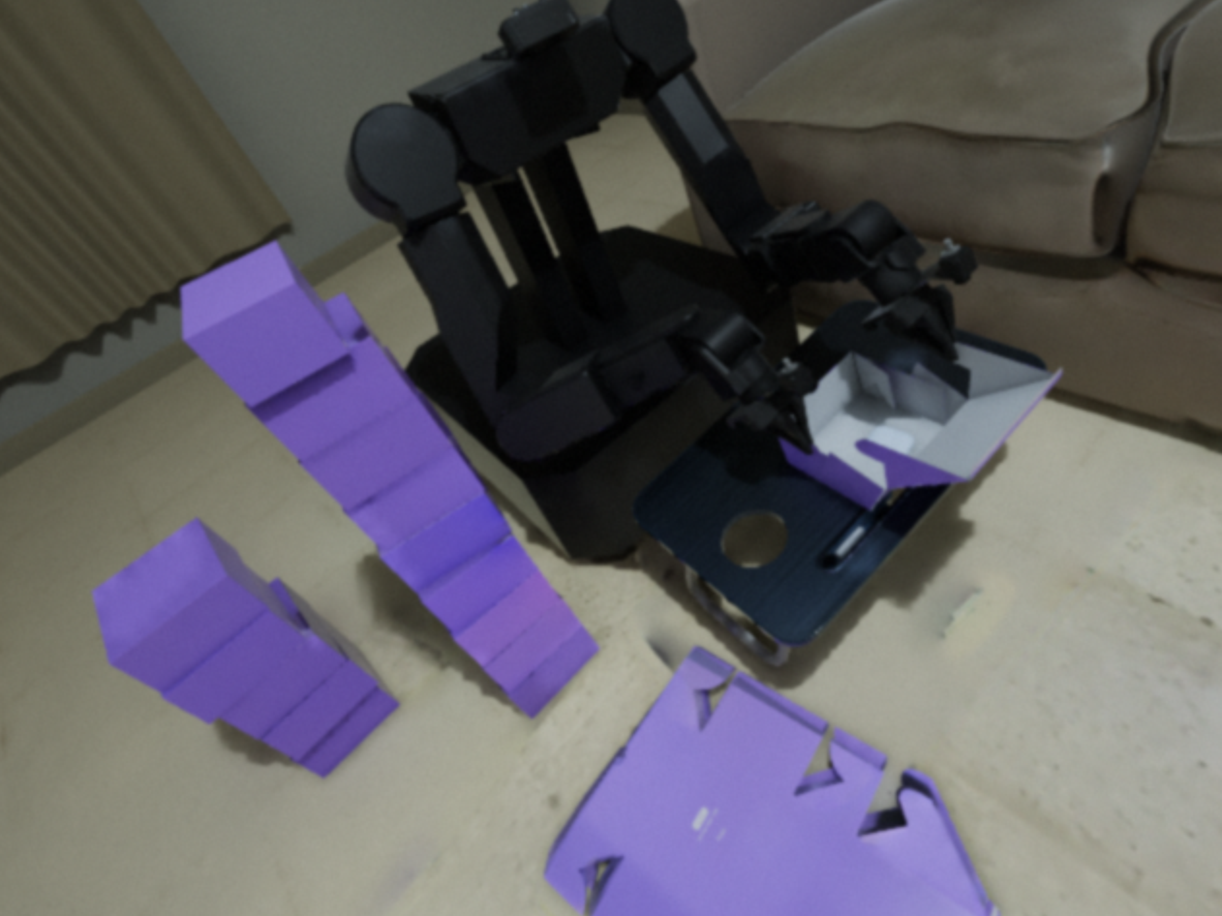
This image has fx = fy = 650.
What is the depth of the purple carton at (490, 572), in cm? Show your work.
Physical span ≈ 12.7 cm
Edge pixels: (434, 615), (522, 549)
Span in pixels = √((522 − 434)² + (615 − 549)²) = 110 px
Distance = focal length × physical span / span in pixels = 650 × 12.7 / 110 = 75.0 cm
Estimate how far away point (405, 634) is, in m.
1.119
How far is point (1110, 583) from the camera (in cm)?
85.9
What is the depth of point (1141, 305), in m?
0.882
